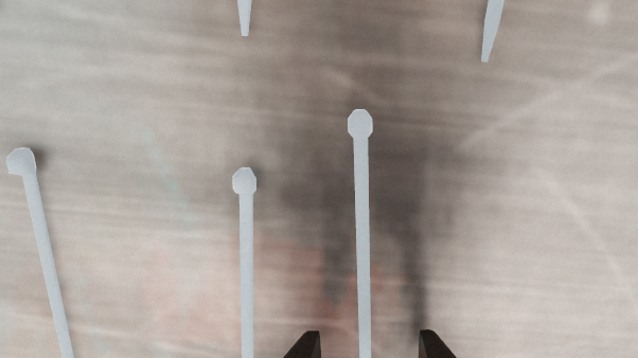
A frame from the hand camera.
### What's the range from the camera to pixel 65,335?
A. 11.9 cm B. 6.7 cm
A.

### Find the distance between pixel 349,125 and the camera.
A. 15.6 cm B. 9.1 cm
B.

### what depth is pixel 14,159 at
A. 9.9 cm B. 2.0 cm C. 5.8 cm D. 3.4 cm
A.

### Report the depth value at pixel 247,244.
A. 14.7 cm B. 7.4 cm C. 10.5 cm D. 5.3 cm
C.

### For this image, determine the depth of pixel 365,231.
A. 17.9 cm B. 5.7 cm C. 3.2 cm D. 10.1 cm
D.

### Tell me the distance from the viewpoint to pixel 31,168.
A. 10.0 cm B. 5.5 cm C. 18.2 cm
A.

